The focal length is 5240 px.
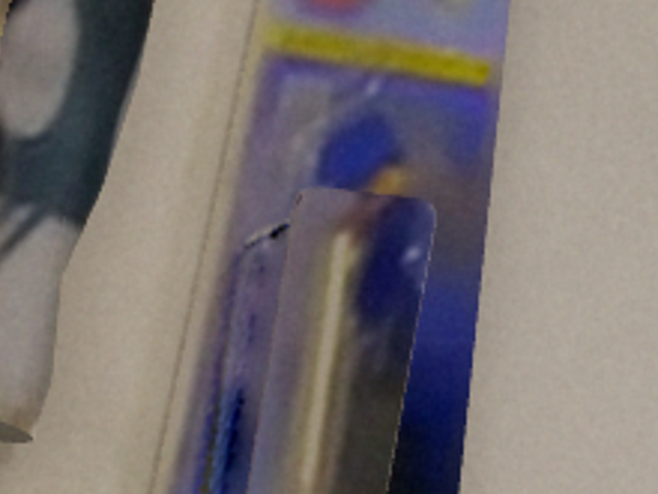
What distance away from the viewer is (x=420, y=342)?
1101mm

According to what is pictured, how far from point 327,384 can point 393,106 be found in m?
0.069

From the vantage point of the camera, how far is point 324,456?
3.532ft

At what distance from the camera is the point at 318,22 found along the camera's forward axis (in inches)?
44.06

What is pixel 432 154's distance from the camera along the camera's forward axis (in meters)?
1.112

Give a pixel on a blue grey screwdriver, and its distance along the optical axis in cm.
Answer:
(25,133), 108.1 cm

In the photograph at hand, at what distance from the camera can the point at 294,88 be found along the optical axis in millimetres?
1115

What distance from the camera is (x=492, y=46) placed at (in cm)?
111.9

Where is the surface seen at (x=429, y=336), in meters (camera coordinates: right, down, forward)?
(0.021, 0.019, 1.102)

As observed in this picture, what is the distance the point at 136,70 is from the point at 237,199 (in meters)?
0.036

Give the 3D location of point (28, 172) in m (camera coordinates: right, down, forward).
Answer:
(-0.062, -0.015, 1.080)

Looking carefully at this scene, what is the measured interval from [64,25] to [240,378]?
0.272 feet

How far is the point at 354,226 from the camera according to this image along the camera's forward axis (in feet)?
3.576

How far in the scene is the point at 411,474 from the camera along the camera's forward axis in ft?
3.588

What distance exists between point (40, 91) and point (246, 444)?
8.6 centimetres
